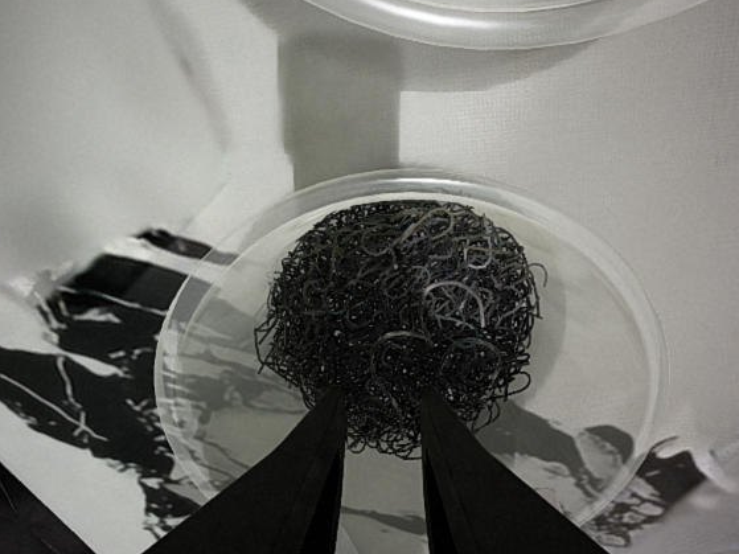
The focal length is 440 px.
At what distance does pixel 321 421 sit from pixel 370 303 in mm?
38

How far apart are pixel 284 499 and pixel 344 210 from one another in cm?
6.8

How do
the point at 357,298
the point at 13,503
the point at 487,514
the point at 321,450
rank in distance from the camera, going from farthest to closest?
the point at 13,503 > the point at 357,298 > the point at 321,450 > the point at 487,514

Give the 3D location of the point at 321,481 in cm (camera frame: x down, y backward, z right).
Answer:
(3.6, -7.8, -0.8)

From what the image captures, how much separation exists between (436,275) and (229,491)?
0.207ft

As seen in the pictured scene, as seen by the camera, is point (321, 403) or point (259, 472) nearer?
point (259, 472)

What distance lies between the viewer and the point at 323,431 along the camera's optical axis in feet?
0.266

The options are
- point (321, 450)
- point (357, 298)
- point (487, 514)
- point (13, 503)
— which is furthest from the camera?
point (13, 503)

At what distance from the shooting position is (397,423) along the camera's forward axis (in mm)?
123

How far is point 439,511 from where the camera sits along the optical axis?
91 mm

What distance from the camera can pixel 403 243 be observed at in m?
0.102

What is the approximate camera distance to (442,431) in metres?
0.080

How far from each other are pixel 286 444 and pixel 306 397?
0.151 feet

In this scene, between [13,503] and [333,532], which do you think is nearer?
[333,532]

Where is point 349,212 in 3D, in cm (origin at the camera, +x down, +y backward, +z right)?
(-1.5, -10.5, -0.4)

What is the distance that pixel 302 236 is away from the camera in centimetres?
11.1

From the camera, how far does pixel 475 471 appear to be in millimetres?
66

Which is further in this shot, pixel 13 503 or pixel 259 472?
pixel 13 503

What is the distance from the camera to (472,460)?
2.73 inches

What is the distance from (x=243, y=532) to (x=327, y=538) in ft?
0.135

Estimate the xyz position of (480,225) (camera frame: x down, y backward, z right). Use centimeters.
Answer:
(-1.3, -10.8, 2.8)

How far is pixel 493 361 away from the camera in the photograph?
115mm
